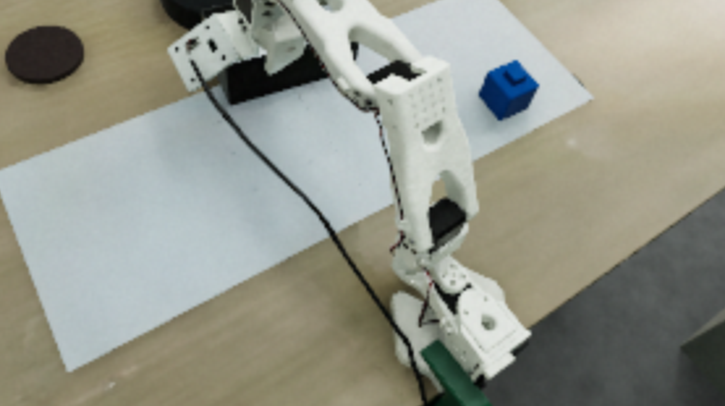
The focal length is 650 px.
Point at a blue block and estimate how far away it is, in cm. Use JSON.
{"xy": [509, 85], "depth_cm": 68.4}
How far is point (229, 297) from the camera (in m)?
0.57
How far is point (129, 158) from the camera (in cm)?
63.2
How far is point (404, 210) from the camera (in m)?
0.47
